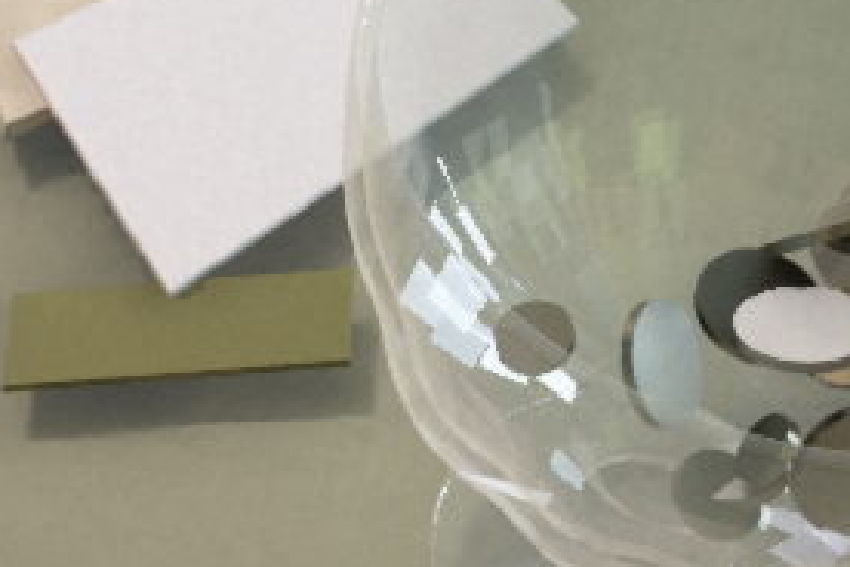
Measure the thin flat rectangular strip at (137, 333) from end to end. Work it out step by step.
Physical size ≈ 4.9 cm
Opposite edges: (6, 343), (350, 317)
Size in pixels = √((350 - 6)² + (343 - 317)²) = 345 px
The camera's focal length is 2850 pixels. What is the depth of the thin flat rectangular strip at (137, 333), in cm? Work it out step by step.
Distance = focal length × physical size / size in pixels = 2850 × 4.9 / 345 = 40.5 cm
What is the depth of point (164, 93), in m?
0.422
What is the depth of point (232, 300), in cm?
40.3
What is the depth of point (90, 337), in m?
0.397
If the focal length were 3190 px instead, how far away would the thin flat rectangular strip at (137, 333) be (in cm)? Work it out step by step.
Distance = focal length × physical size / size in pixels = 3190 × 4.9 / 345 = 45.3 cm
